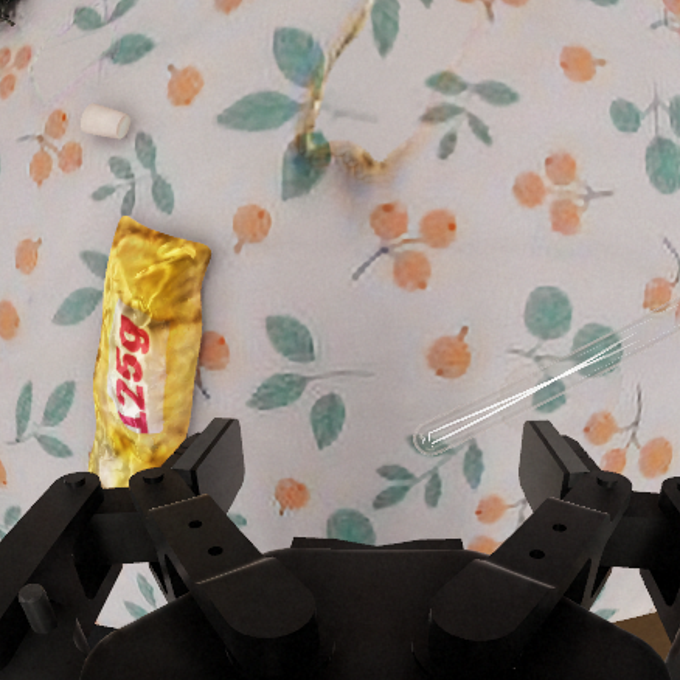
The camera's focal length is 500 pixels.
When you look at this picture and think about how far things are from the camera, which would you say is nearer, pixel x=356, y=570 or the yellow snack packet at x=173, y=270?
pixel x=356, y=570
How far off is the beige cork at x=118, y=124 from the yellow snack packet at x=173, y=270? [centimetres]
9.7 centimetres
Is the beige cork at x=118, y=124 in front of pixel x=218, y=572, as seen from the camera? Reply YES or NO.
NO
